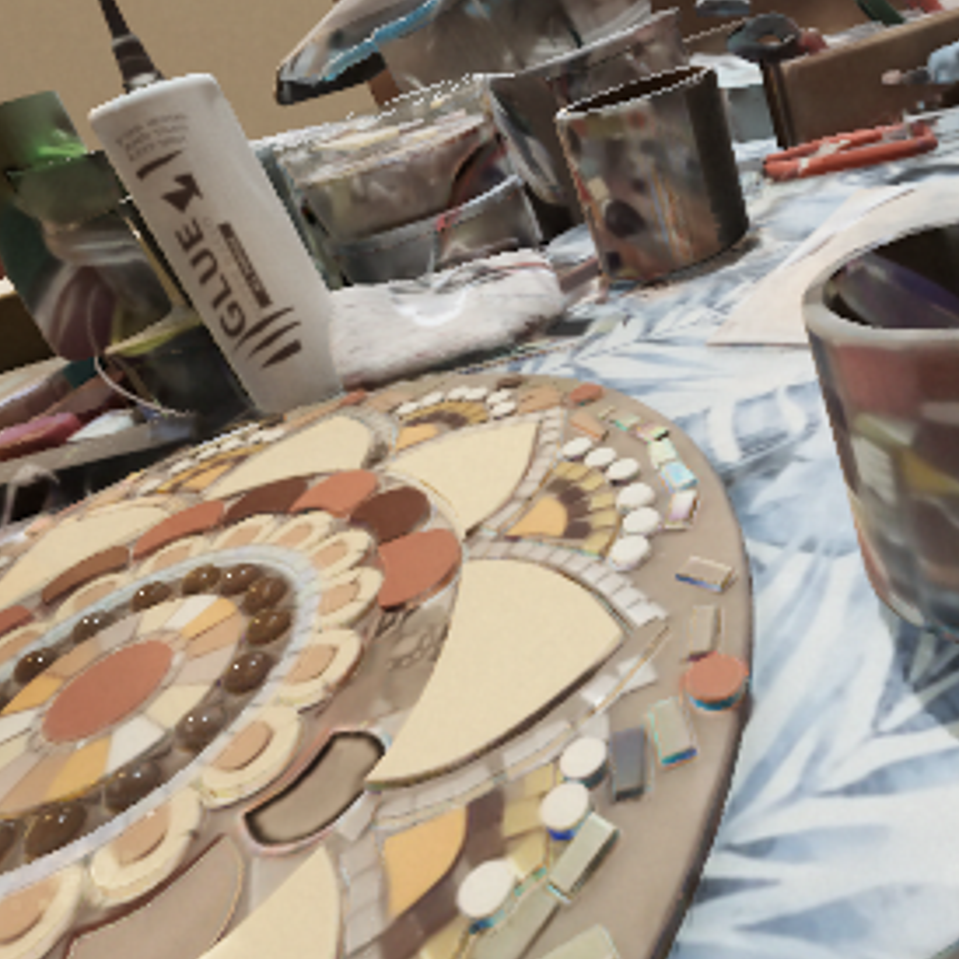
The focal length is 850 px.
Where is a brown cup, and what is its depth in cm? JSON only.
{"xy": [631, 204], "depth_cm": 55.5}
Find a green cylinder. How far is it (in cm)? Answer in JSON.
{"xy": [82, 295], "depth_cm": 60.0}
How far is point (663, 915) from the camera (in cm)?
18.4
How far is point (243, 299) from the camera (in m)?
0.533
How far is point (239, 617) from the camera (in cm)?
33.9
